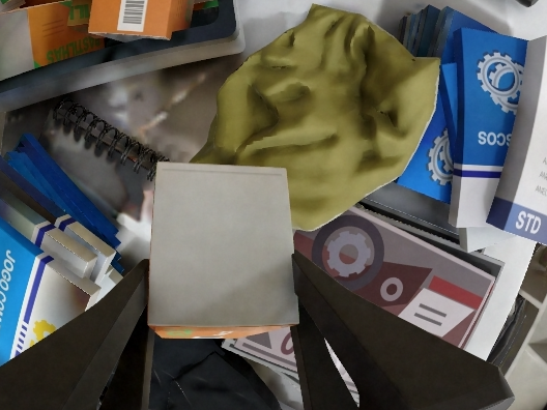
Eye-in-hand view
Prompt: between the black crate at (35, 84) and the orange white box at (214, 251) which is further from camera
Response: The black crate, it's more distant.

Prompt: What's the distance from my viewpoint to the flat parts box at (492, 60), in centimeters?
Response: Roughly 18.4 cm.

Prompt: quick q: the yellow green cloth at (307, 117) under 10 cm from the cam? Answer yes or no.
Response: no

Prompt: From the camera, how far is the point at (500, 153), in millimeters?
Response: Maybe 196 mm.

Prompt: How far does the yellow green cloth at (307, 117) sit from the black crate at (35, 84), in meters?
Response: roughly 0.167 m

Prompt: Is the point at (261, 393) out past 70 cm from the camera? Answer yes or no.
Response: no

